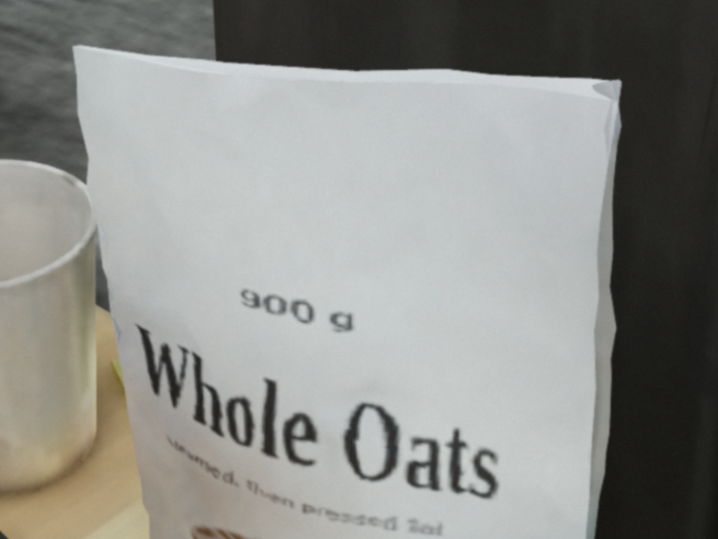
range the surface at 519,117 to the surface at 354,262: 61 mm
the surface at 519,117 camera distance: 424 mm
the surface at 642,281-the surface at 130,381 closer to camera: the surface at 130,381
depth excess of the surface at 626,170 over the surface at 354,262: 496 mm
the surface at 327,351 distance from viewpoint: 460 mm
